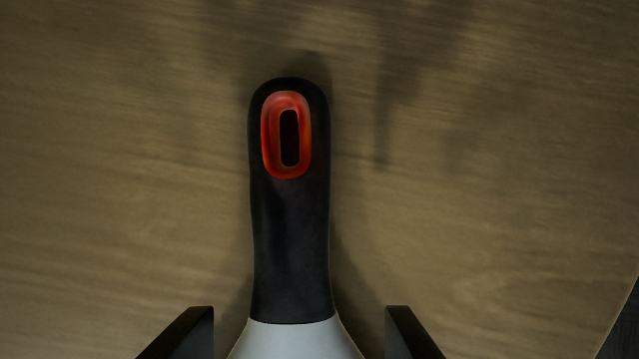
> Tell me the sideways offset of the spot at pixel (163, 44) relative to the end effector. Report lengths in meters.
0.071 m to the left, roughly.
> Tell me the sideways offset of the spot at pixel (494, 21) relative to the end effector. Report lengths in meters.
0.094 m to the right, roughly.
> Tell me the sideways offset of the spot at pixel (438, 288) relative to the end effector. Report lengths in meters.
0.067 m to the right, roughly.
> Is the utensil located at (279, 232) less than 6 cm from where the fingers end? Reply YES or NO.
YES
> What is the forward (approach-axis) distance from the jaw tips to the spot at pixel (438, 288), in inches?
About 2.1 in.
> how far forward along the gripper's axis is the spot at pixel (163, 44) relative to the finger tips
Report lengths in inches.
The spot at pixel (163, 44) is 1.9 in ahead.
